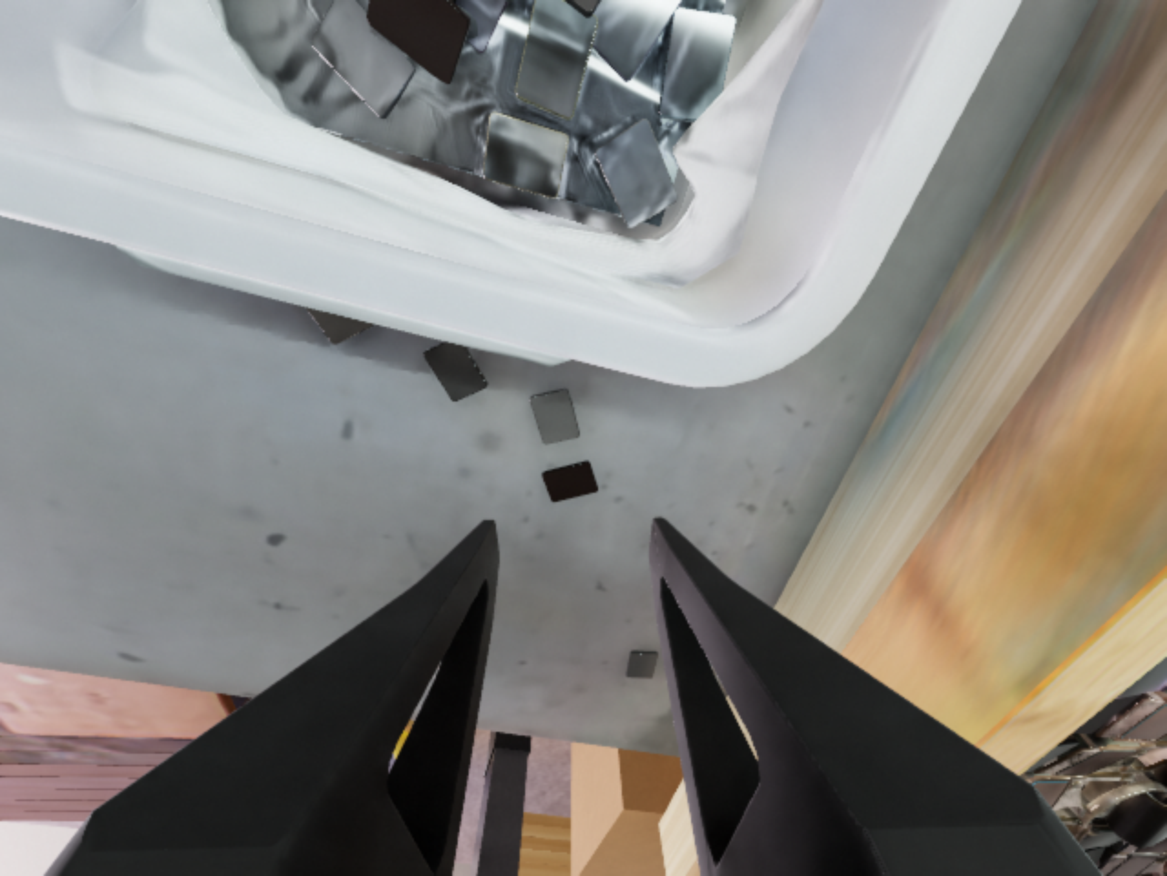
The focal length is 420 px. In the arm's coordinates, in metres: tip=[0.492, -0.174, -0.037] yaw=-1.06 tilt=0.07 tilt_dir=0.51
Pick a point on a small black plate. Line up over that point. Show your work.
Small black plate: pixel (577, 475)
Spot straight below the gripper: (573, 453)
Error right in the picture: about 0.001 m
Error up in the picture: about -0.009 m
Picture right, in the arm's axes = (cos(yaw), sin(yaw)) = (cos(-1.06), sin(-1.06)) = (0.489, -0.872)
Picture up, in the arm's axes = (-sin(yaw), cos(yaw)) = (0.872, 0.489)
Move = error right * picture right + error up * picture up = 0.001 * (0.489, -0.872) + (-0.009) * (0.872, 0.489) = (-0.007, -0.005) m
Target = tip + move = (0.492, -0.174) + (-0.007, -0.005) = (0.485, -0.179) m
Distance to move = sqrt((-0.007)^2 + (-0.005)^2) = 0.009 m
Lined up before the move (within 0.02 m)? 0.009 < 0.02, so yes
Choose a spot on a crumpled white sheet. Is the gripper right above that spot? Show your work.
Crumpled white sheet: pixel (154, 72)
Spot straight below the gripper: (573, 453)
Error right in the picture: about -0.087 m
Error up in the picture: about 0.101 m
Picture right, in the arm's axes = (cos(yaw), sin(yaw)) = (cos(-1.06), sin(-1.06)) = (0.489, -0.872)
Picture up, in the arm's axes = (-sin(yaw), cos(yaw)) = (0.872, 0.489)
Move = error right * picture right + error up * picture up = -0.087 * (0.489, -0.872) + 0.101 * (0.872, 0.489) = (0.046, 0.125) m
Target = tip + move = (0.492, -0.174) + (0.046, 0.125) = (0.538, -0.049) m
Distance to move = sqrt(0.046^2 + 0.125^2) = 0.133 m
Lined up (within 0.02 m)? 0.133 >= 0.02, so no
